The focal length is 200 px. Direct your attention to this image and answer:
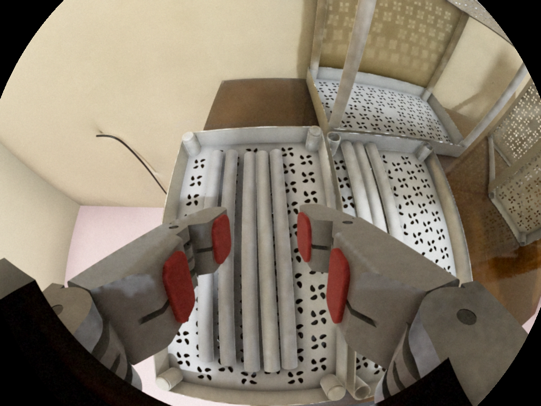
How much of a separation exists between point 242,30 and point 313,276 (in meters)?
0.420

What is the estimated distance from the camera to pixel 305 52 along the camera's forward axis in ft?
1.035

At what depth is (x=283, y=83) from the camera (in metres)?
0.355

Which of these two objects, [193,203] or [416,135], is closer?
[193,203]

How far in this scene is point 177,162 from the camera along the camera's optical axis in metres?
0.238

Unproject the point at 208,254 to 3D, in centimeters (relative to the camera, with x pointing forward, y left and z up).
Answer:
(11.6, 3.8, -3.1)

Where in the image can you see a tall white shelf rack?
[332, 75]

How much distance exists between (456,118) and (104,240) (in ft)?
5.856

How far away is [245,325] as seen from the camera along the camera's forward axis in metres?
0.170

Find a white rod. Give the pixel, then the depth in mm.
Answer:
(227,192), 230 mm

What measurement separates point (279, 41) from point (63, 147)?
91.9 centimetres

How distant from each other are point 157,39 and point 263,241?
1.431 ft

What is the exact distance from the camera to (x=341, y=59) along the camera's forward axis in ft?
1.054

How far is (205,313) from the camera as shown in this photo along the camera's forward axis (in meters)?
0.174

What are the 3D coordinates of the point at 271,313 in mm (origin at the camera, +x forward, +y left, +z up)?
(174, -1, -107)

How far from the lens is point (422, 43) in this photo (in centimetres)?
23.2

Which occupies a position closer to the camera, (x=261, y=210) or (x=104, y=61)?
(x=261, y=210)

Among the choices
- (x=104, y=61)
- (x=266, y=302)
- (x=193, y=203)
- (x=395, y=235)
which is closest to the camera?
(x=266, y=302)

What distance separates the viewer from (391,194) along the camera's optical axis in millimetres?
226
